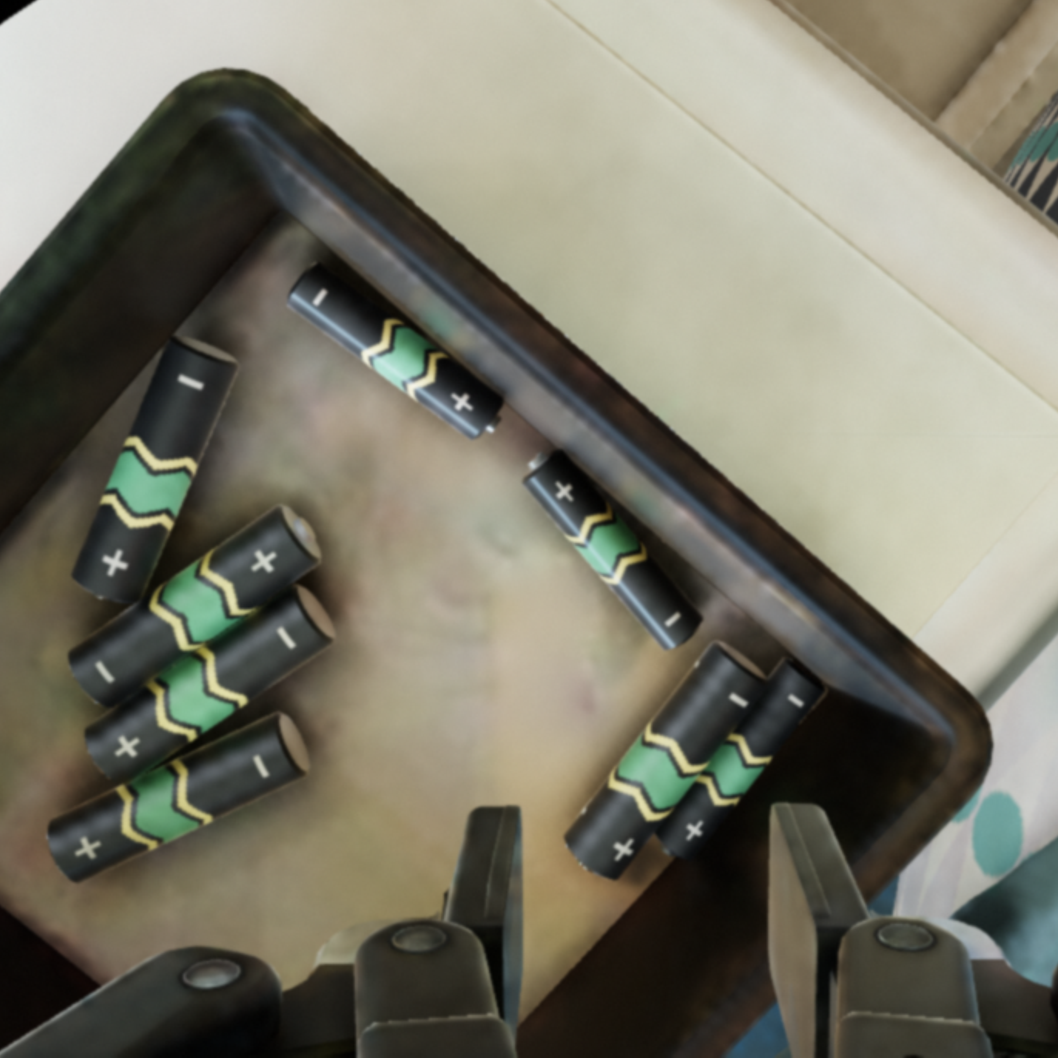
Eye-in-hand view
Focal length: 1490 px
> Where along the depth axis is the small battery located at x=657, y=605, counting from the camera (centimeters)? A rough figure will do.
27 cm
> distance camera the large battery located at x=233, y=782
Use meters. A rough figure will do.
0.27 m
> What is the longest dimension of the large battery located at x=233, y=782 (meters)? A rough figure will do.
0.05 m
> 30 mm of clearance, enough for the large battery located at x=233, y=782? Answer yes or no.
Yes
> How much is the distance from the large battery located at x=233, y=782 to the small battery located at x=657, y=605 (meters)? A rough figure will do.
0.08 m
